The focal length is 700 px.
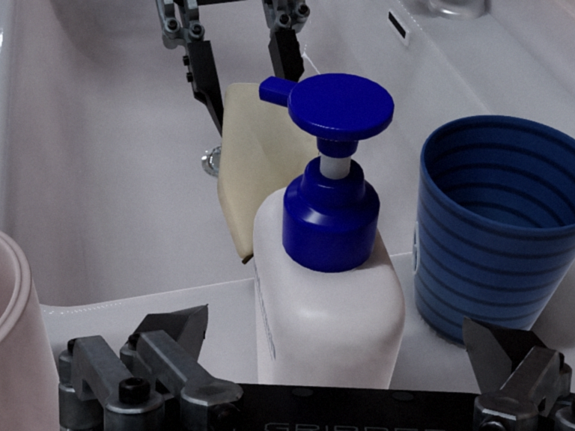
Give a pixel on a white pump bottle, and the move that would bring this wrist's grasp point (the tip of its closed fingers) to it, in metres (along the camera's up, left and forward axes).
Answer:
(316, 236), offset (0.027, 0.007, -0.026)

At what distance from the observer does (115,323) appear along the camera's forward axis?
349mm

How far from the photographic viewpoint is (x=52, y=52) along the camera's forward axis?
2.310 ft

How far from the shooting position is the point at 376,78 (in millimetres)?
690

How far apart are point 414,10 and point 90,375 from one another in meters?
0.553

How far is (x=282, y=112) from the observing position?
398 mm

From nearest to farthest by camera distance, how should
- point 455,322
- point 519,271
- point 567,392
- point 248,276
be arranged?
point 567,392, point 519,271, point 455,322, point 248,276

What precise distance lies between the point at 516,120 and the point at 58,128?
429 mm

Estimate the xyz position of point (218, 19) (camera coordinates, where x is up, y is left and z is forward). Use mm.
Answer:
(237, 84, 853)

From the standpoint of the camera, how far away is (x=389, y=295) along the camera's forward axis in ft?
0.710

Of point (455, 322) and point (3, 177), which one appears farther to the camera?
point (3, 177)

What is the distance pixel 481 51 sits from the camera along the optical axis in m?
0.572

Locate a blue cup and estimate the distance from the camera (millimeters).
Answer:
(508, 229), 276 millimeters

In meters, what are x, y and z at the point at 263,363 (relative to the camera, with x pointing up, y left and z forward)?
(-0.056, 0.009, 0.267)

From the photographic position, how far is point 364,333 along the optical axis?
209 mm

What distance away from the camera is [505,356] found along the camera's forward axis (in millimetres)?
174

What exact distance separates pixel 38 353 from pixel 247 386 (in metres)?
0.142

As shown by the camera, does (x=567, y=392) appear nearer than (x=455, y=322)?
Yes

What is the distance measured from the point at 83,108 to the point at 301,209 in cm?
55.3
